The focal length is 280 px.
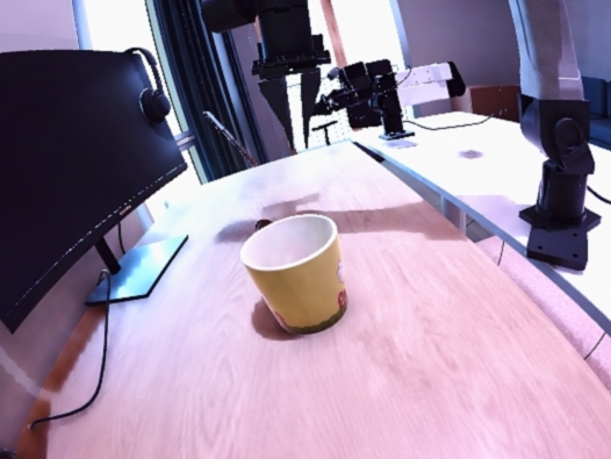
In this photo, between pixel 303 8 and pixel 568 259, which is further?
pixel 303 8

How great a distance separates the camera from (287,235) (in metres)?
0.268

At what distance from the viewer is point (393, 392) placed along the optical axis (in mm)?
163

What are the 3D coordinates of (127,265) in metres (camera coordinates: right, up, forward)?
(-0.345, -0.067, 0.466)

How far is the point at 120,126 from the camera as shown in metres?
0.417

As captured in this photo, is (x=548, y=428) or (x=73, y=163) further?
(x=73, y=163)

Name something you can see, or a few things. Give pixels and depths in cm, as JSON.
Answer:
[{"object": "floral coffee cup", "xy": [309, 305], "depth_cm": 21.3}, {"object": "black headphones", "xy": [160, 107], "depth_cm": 50.3}, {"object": "black monitor", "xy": [83, 158], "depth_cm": 32.2}]

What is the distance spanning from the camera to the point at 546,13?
0.132m

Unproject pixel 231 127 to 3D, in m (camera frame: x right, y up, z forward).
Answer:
(-0.587, 0.799, 2.063)

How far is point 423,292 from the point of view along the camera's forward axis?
23.6 cm

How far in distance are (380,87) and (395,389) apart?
0.737 metres

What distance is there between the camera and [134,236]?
0.617m

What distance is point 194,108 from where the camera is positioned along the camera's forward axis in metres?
1.777

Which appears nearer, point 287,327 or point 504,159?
point 287,327

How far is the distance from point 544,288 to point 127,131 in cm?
153.2

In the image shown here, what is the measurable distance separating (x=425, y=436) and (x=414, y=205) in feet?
1.037

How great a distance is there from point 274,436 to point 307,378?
2.08 inches

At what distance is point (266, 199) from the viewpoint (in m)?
0.579
